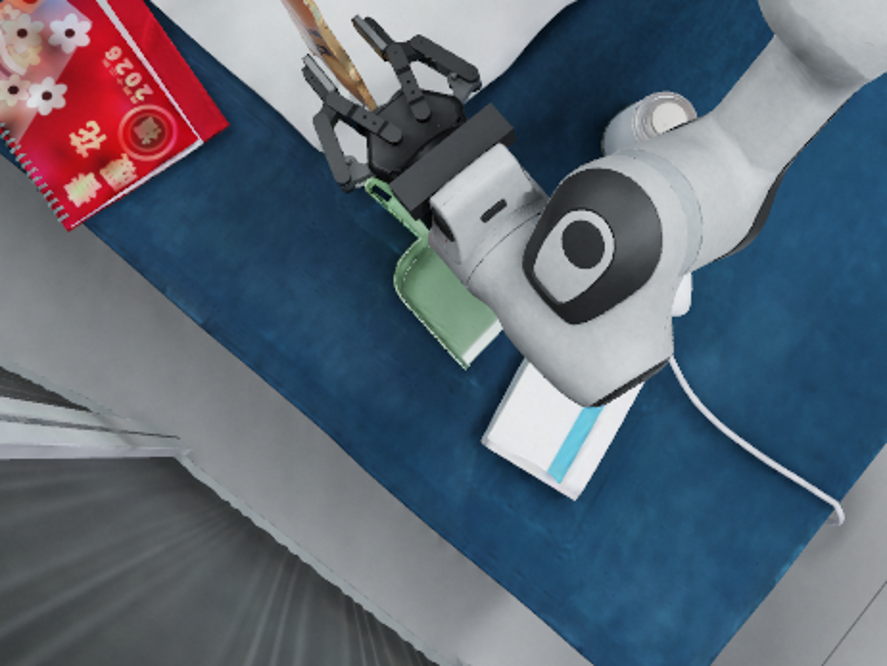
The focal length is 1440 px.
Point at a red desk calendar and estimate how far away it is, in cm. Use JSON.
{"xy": [83, 81], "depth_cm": 129.4}
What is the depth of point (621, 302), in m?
0.937
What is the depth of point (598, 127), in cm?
132.7
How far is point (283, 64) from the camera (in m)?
1.311
